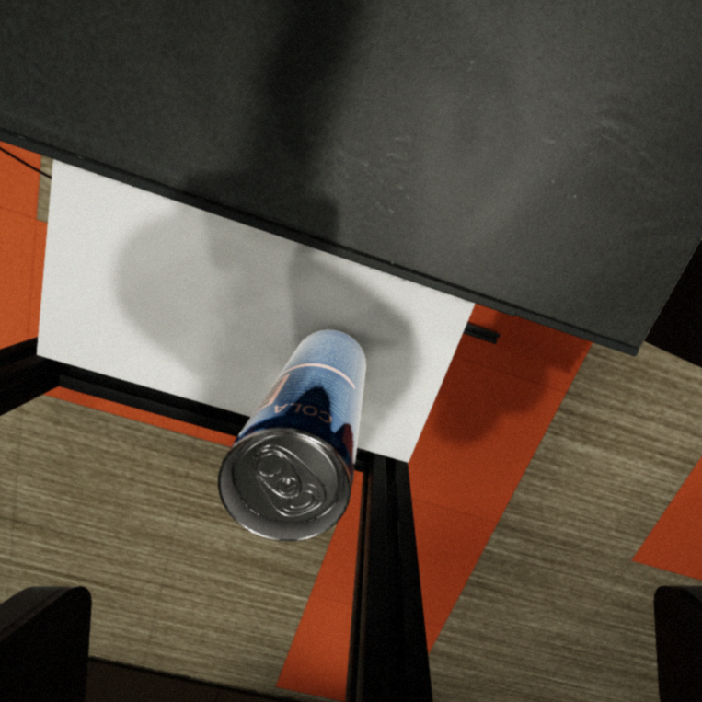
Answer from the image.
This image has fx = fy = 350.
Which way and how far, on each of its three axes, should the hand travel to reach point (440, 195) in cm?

3.7 cm right / 14.5 cm up / 16.0 cm forward

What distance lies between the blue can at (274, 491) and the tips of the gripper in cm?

Around 9.4 cm

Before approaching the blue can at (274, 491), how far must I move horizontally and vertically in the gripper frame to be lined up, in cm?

4.2 cm left / 1.1 cm down

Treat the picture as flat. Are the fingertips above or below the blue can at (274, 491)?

Below

